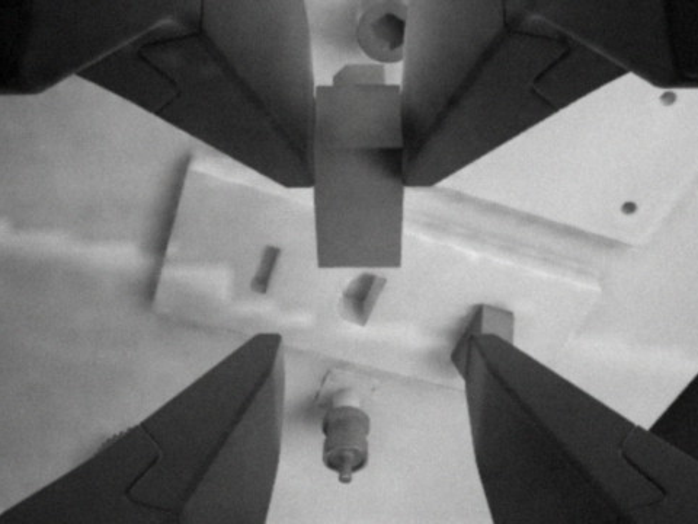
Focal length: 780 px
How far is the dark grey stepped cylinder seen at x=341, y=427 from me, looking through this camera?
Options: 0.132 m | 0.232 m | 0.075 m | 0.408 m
0.232 m
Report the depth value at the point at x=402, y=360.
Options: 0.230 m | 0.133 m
0.230 m
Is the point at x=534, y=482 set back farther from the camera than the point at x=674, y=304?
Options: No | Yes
No
